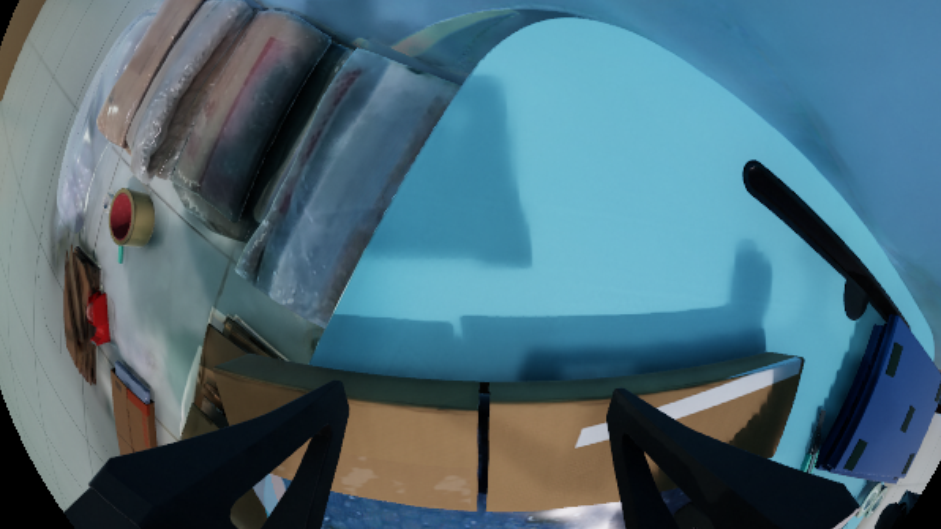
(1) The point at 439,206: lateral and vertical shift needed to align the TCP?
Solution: Left 1.9 cm / up 4.4 cm
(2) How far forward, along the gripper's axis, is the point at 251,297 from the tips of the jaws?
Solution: ~28.1 cm
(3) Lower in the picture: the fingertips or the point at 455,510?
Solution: The point at 455,510
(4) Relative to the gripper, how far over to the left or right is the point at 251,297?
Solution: Left 32.3 cm
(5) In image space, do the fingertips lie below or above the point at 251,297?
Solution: Below
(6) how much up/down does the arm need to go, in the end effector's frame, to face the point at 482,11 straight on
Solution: Up 16.8 cm
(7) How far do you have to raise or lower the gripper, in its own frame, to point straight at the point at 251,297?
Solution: Down 13.2 cm
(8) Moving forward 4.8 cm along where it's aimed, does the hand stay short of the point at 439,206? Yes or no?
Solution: Yes
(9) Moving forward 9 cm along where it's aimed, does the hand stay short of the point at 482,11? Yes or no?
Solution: Yes
